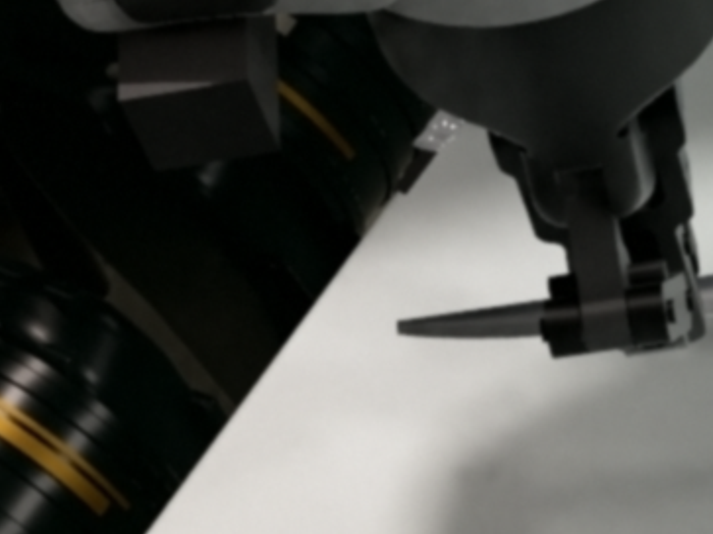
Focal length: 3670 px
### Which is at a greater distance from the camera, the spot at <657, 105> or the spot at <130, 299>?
I think the spot at <130, 299>.

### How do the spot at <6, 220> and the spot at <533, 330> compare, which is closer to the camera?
The spot at <533, 330>, by the look of it.

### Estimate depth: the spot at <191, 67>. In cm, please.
Approximately 68.8 cm.

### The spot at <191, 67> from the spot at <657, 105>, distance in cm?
Roughly 10.7 cm in a straight line.

